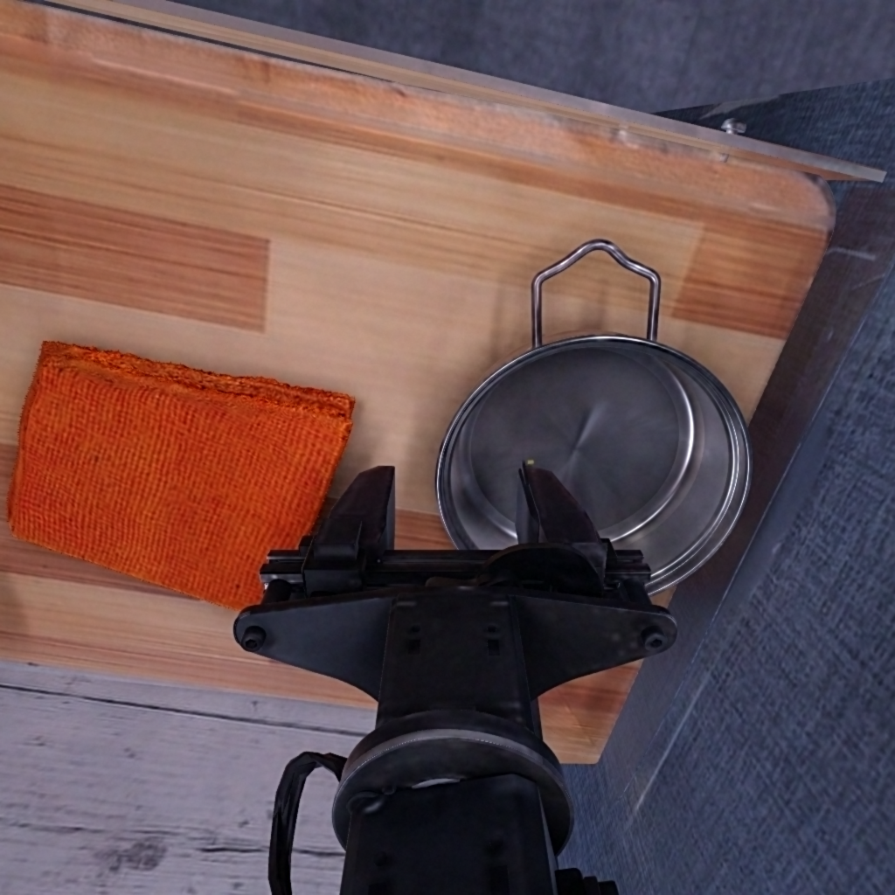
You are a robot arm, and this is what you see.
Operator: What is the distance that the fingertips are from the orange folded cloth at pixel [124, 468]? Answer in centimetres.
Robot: ~12.1 centimetres
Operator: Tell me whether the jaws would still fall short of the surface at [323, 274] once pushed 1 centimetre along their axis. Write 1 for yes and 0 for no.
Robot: 1
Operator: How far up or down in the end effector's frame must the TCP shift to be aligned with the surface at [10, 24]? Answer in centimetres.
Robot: 13.4 centimetres up
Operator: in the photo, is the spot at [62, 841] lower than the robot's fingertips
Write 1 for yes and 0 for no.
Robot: 1
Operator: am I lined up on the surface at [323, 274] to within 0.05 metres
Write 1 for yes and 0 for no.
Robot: 0
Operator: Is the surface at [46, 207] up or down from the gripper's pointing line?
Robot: Up
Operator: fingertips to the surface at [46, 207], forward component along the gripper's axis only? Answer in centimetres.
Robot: ~2.6 centimetres
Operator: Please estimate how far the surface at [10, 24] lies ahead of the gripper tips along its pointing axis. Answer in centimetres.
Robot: ~2.5 centimetres
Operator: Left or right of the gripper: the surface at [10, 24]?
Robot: Left
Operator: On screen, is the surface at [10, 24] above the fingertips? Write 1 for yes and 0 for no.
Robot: 1
